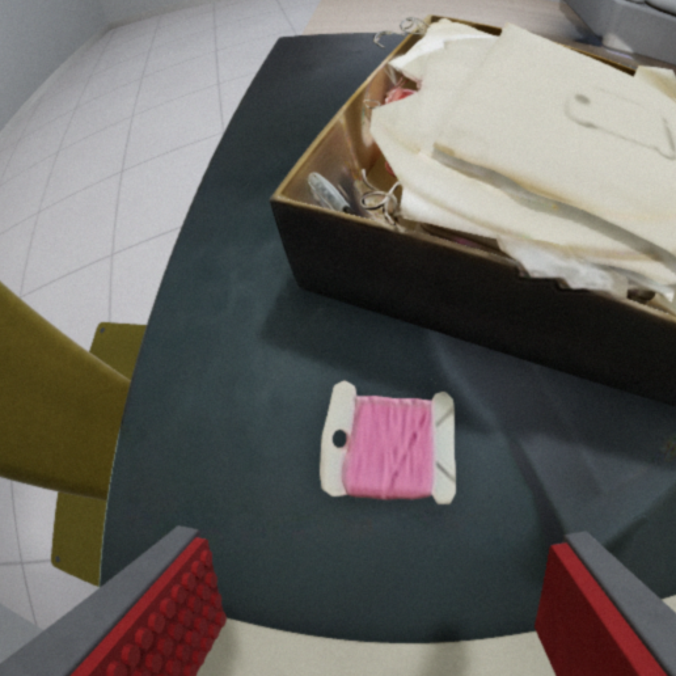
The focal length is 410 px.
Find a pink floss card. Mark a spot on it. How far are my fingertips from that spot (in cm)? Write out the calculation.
Where the fingertips would meet: at (379, 589), depth ≈ 6.3 cm
Pink floss card: at (400, 432), depth ≈ 12.2 cm
Forward = object depth - fingertip depth = 12.2 - 6.3 = 5.9 cm
Right of the fingertips ≈ 0.4 cm
Down from the fingertips ≈ -1.3 cm
Distance = √(forward² + right² + down²) = √(5.9² + 0.4² + (-1.3)²) = 6.1 cm
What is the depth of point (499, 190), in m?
0.106
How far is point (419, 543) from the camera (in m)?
0.110
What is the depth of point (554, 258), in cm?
9.5
